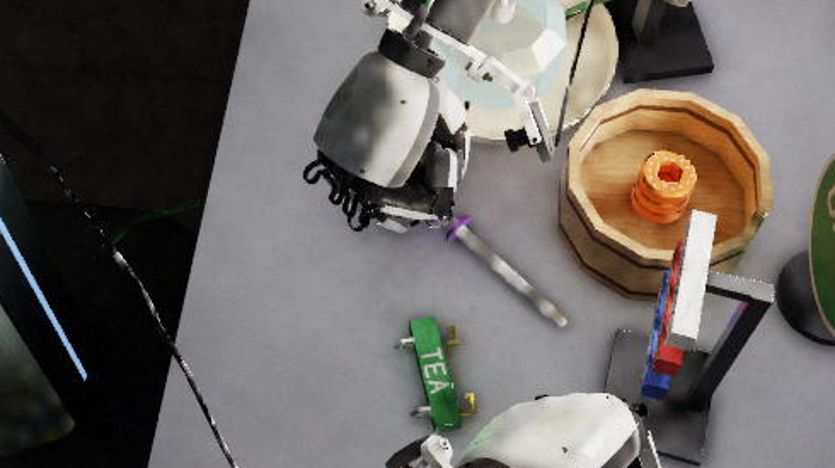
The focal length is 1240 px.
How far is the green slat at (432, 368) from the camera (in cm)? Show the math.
Actual span ≈ 8.6 cm
Edges: (421, 318), (447, 430)
Span in the image = sqrt((447 - 421)^2 + (430 - 318)^2) = 115 px
Depth = focal length * actual span / span in the image = 1240 * 8.6 / 115 = 92.7 cm
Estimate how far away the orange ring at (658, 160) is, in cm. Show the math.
Actual span ≈ 3.9 cm
Edges: (641, 168), (693, 186)
Span in the image = sqrt((693 - 641)^2 + (186 - 168)^2) = 55 px
Depth = focal length * actual span / span in the image = 1240 * 3.9 / 55 = 87.9 cm
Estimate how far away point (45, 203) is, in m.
1.629
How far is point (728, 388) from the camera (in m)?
0.910
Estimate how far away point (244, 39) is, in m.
1.111
